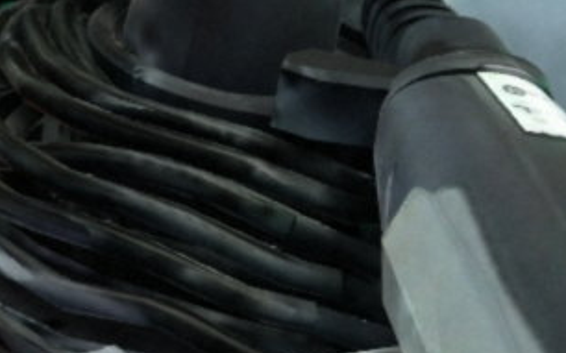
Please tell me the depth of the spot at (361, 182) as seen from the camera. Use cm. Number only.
53.6
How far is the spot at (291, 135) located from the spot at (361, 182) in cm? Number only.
1.7
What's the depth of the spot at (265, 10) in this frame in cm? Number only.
54.0
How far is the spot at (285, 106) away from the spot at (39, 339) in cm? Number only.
6.6
